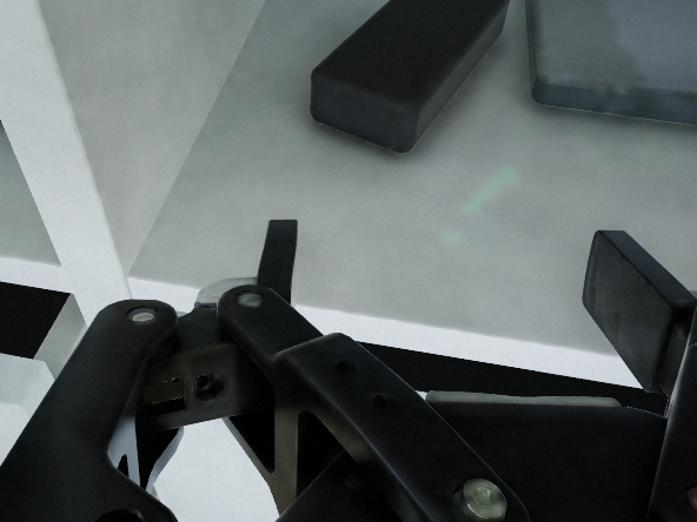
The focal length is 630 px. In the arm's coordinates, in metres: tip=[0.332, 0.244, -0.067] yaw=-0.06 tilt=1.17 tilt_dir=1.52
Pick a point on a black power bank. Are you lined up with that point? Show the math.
Black power bank: pixel (390, 48)
Going straight down, the gripper lands at: (421, 308)
Error right in the picture ≈ -0.007 m
Error up in the picture ≈ 0.105 m
Picture right, in the arm's axes = (cos(yaw), sin(yaw)) = (cos(-0.06), sin(-0.06)) = (0.998, -0.060)
Picture up, in the arm's axes = (-sin(yaw), cos(yaw)) = (0.060, 0.998)
Move = error right × picture right + error up × picture up = -0.007 × (0.998, -0.060) + 0.105 × (0.060, 0.998) = (-0.001, 0.105) m
Goal = tip + move = (0.332, 0.244) + (-0.001, 0.105) = (0.331, 0.349) m
Distance to move = √((-0.001)² + 0.105²) = 0.105 m
Lined up (within 0.02 m)? 0.105 ≥ 0.02, so no
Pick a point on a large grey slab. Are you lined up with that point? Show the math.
Large grey slab: pixel (605, 35)
Going straight down, the gripper lands at: (421, 308)
Error right in the picture ≈ 0.091 m
Error up in the picture ≈ 0.139 m
Picture right, in the arm's axes = (cos(yaw), sin(yaw)) = (cos(-0.06), sin(-0.06)) = (0.998, -0.060)
Picture up, in the arm's axes = (-sin(yaw), cos(yaw)) = (0.060, 0.998)
Move = error right × picture right + error up × picture up = 0.091 × (0.998, -0.060) + 0.139 × (0.060, 0.998) = (0.099, 0.133) m
Goal = tip + move = (0.332, 0.244) + (0.099, 0.133) = (0.431, 0.377) m
Distance to move = √(0.099² + 0.133²) = 0.166 m
Lined up (within 0.02 m)? 0.166 ≥ 0.02, so no
